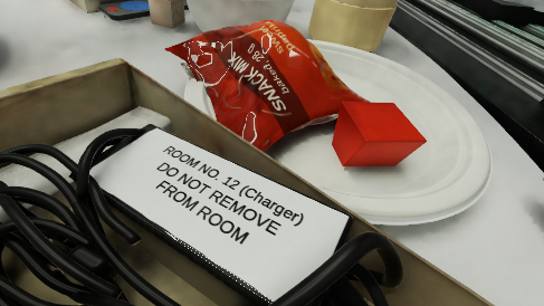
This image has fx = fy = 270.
**Pick the nearer of the red block at (372, 140) and the coiled black cable at (99, 256).**
Checking the red block at (372, 140) against the coiled black cable at (99, 256), the one with less depth is the coiled black cable.

**Out of pixel (44, 65) and the letter block at (166, 5), which is closer in?**
Of pixel (44, 65) and the letter block at (166, 5), the shallower in depth is pixel (44, 65).

**I want to know how far the red chips bag at (246, 96) is from the camera.**
The distance from the camera to the red chips bag at (246, 96) is 7.1 inches.

